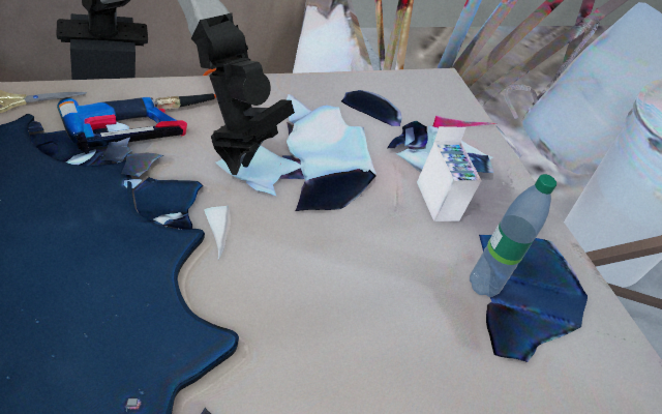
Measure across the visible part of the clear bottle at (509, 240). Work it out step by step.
True size ≈ 6.4 cm
Edges: (494, 231), (526, 251)
Size in the image = √((526 − 494)² + (251 − 231)²) = 38 px
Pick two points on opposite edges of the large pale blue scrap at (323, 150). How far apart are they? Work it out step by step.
True size ≈ 16.8 cm
Edges: (293, 154), (367, 145)
Size in the image = √((367 − 293)² + (154 − 145)²) = 75 px
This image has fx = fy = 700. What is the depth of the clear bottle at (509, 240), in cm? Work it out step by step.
Distance = focal length × true size / size in the image = 700 × 6.4 / 38 = 117.9 cm
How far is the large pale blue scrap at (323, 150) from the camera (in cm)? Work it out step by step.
Distance = focal length × true size / size in the image = 700 × 16.8 / 75 = 156.8 cm
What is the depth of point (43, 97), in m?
1.40
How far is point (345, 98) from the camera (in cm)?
163.4
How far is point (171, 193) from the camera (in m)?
1.31
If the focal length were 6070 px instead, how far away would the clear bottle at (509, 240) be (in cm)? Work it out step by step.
Distance = focal length × true size / size in the image = 6070 × 6.4 / 38 = 1022.3 cm
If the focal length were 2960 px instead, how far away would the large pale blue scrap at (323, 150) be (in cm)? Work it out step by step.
Distance = focal length × true size / size in the image = 2960 × 16.8 / 75 = 663.0 cm
